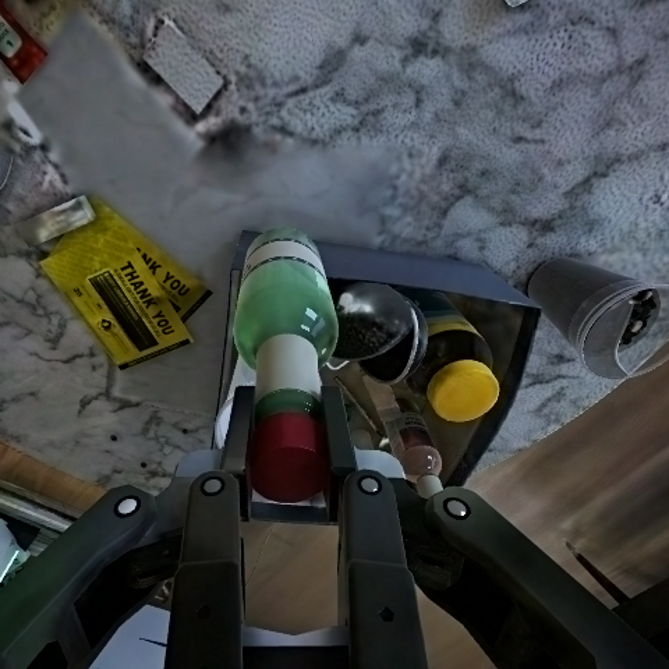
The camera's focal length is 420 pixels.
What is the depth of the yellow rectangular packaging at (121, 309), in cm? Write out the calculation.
Actual span ≈ 15.2 cm
Edge pixels: (79, 242), (151, 358)
Span in pixels = √((151 - 79)² + (358 - 242)²) = 137 px
Depth = focal length × actual span / span in pixels = 420 × 15.2 / 137 = 46.6 cm
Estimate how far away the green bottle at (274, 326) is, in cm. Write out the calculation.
Actual span ≈ 4.6 cm
Edge pixels: (232, 329), (338, 324)
Span in pixels = √((338 - 232)² + (329 - 324)²) = 106 px
Depth = focal length × actual span / span in pixels = 420 × 4.6 / 106 = 18.2 cm
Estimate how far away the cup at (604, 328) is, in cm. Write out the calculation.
Actual span ≈ 9.4 cm
Edge pixels: (592, 374), (619, 274)
Span in pixels = √((619 - 592)² + (374 - 274)²) = 104 px
Depth = focal length × actual span / span in pixels = 420 × 9.4 / 104 = 38.0 cm
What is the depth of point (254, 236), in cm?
41.8
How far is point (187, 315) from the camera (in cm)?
48.1
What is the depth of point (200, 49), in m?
0.357
